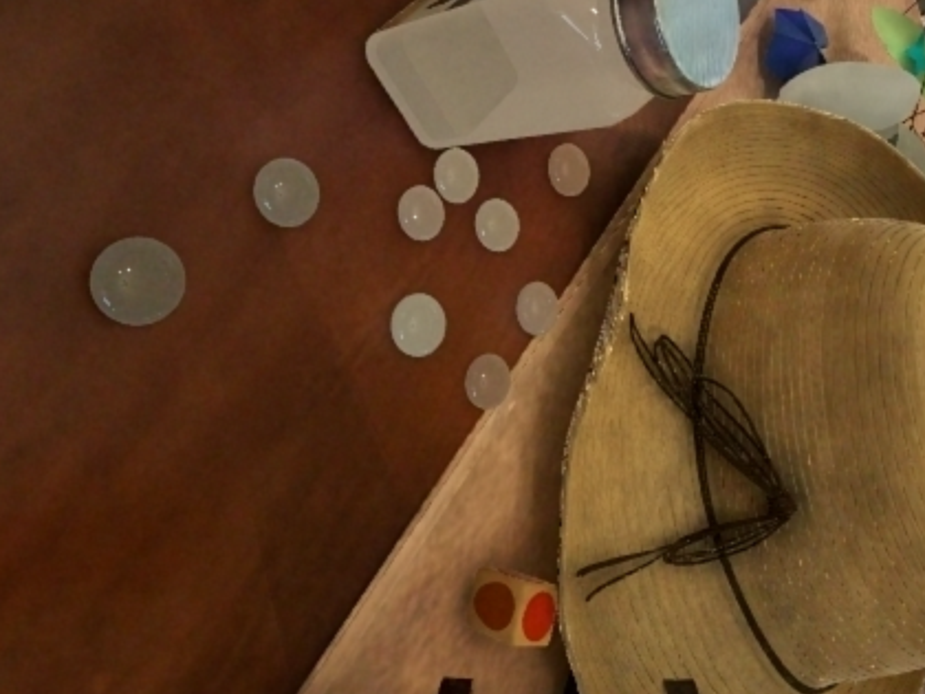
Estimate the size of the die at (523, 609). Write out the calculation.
True size ≈ 2.9 cm
Endpoints: (471, 598), (554, 617)
Apparent size = √((554 − 471)² + (617 − 598)²) = 85 px
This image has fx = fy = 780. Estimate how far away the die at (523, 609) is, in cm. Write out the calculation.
Depth = focal length × true size ÷ apparent size = 780 × 2.9 ÷ 85 = 26.6 cm
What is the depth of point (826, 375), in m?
0.282
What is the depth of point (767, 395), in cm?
29.5
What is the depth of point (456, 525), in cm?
26.9
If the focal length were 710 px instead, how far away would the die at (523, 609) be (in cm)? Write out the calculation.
Depth = focal length × true size ÷ apparent size = 710 × 2.9 ÷ 85 = 24.2 cm
